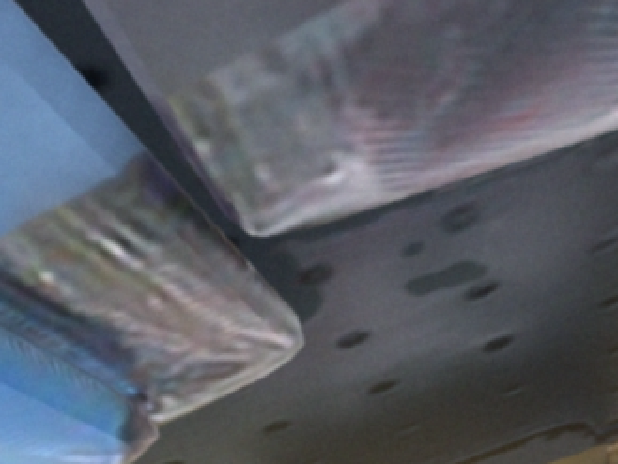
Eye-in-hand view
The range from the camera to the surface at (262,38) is 9 cm.
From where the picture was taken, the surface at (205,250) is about 11 cm away.
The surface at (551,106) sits 11 cm from the camera.
